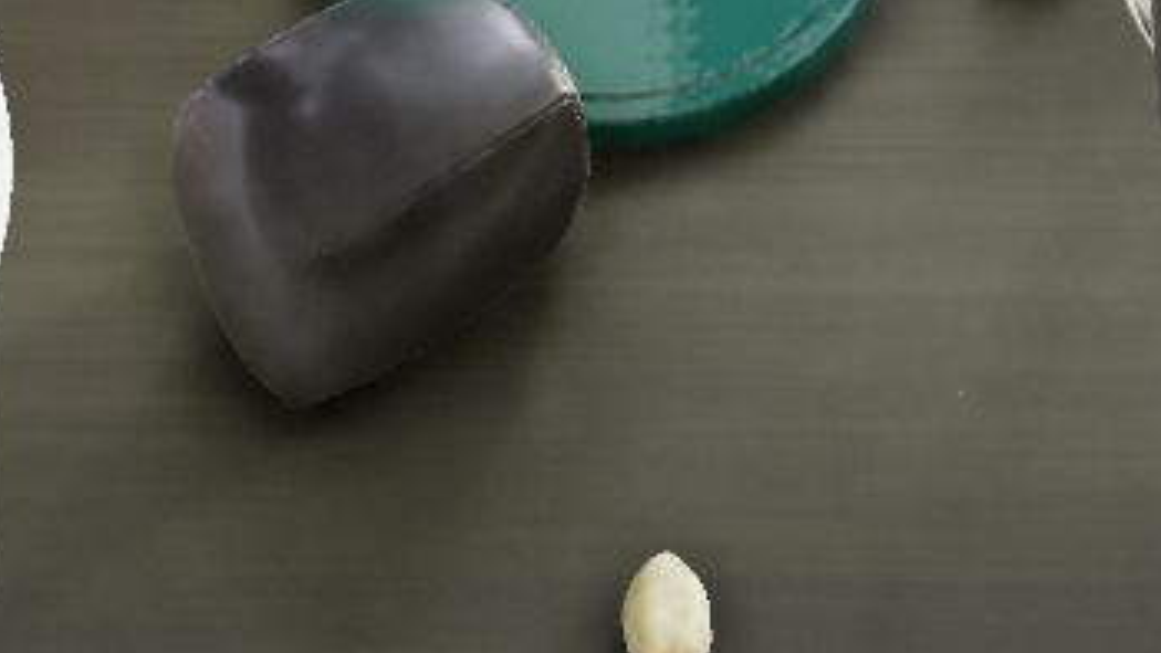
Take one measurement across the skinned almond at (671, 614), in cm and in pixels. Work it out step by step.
True span ≈ 1.2 cm
Edge pixels: (624, 614), (709, 614)
Span in pixels = 709 - 624 = 85 px
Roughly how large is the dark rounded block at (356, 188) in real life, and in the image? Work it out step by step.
True span ≈ 6.0 cm
Edge pixels: (199, 276), (567, 72)
Span in pixels = √((567 - 199)² + (276 - 72)²) = 421 px
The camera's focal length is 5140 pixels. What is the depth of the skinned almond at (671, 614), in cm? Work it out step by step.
Distance from the camera = focal length · true span / span in pixels = 5140 · 1.2 / 85 = 72.6 cm
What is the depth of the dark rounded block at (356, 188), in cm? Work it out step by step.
Distance from the camera = focal length · true span / span in pixels = 5140 · 6.0 / 421 = 73.3 cm
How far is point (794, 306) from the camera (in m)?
0.753
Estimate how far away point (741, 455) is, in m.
0.738
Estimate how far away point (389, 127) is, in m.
0.716
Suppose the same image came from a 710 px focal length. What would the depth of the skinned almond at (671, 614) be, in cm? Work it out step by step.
Distance from the camera = focal length · true span / span in pixels = 710 · 1.2 / 85 = 10.0 cm
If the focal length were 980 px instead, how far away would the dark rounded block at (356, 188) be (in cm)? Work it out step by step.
Distance from the camera = focal length · true span / span in pixels = 980 · 6.0 / 421 = 14.0 cm
